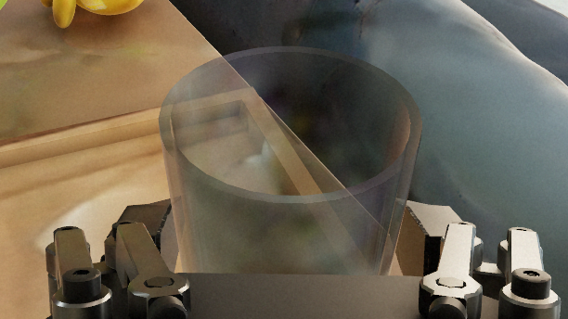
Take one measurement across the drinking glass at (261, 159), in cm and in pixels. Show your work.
Physical size ≈ 6.2 cm
Opposite edges: (163, 158), (415, 162)
Size in pixels = √((415 − 163)² + (162 − 158)²) = 252 px
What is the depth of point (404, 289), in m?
0.139
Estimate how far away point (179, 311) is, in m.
0.116
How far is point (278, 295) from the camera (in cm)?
13.5
